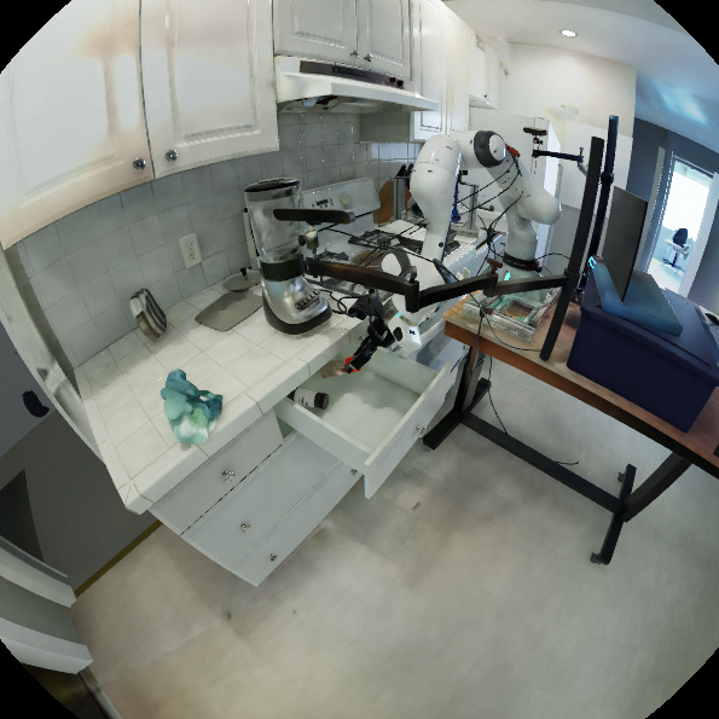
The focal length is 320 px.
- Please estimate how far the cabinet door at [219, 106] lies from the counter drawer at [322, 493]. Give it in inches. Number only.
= 49.4
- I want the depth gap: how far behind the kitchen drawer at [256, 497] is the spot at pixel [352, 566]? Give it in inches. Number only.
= 14.0
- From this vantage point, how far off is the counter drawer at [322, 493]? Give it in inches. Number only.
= 43.1
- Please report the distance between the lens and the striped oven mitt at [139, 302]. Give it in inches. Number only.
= 29.9
